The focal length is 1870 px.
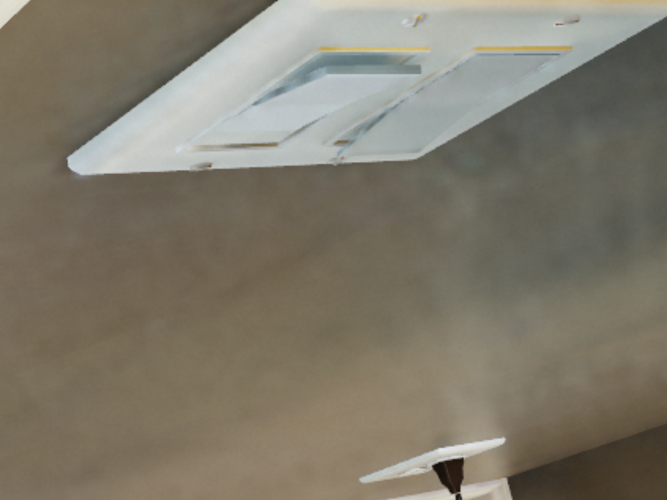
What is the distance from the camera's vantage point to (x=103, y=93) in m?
0.438

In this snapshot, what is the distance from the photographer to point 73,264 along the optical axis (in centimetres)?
59.3

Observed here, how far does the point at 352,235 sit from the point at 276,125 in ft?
0.592

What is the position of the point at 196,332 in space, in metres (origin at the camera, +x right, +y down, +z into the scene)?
(-0.055, 0.033, 0.753)

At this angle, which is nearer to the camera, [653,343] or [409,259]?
[409,259]

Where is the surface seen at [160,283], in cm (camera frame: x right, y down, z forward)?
(-6.0, 1.1, 65.0)

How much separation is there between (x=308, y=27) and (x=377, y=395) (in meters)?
0.673

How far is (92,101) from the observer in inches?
17.40

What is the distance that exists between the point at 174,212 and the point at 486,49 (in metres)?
0.142

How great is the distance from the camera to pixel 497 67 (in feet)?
1.533

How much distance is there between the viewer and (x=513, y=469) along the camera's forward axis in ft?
6.007

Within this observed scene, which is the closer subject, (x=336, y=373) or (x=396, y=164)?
(x=396, y=164)

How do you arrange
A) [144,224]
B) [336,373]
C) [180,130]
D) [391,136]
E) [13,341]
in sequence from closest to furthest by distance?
[180,130]
[391,136]
[144,224]
[13,341]
[336,373]

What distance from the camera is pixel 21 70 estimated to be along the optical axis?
1.344 ft

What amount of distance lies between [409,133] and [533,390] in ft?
2.448

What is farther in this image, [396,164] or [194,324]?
[194,324]

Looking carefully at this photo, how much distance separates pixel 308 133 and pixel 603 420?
1101 mm

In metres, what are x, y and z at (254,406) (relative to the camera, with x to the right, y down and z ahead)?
(-0.042, 0.083, 0.994)

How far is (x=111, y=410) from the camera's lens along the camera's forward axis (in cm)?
89.6

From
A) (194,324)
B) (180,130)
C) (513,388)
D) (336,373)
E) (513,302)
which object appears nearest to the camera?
(180,130)

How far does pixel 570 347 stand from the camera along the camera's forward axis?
1.067 m

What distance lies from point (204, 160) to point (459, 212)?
18.4 centimetres

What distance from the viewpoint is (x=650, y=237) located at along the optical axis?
2.618 ft
